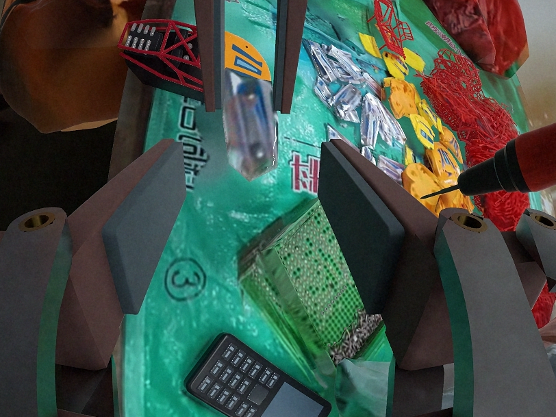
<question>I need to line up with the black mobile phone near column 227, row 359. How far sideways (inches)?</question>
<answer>That's 0.6 in left.</answer>
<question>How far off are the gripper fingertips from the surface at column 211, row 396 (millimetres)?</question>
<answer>About 176 mm.</answer>
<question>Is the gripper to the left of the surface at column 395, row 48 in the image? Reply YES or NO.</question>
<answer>YES</answer>
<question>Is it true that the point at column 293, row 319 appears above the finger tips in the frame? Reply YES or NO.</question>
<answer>NO.</answer>
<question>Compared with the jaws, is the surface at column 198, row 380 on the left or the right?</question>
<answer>Left, as far as I can tell.</answer>
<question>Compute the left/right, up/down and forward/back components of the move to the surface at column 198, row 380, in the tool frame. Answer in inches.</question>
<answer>Shift 1.4 in left, 6.3 in down and 1.2 in forward.</answer>
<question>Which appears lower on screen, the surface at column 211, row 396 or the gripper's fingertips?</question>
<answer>In the image, the surface at column 211, row 396 appears lower than the gripper's fingertips.</answer>
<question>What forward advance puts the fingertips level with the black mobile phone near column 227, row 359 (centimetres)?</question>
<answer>Roughly 4.5 cm ahead of the tips.</answer>
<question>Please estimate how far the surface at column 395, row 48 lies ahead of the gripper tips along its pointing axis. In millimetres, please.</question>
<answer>348 mm more.</answer>
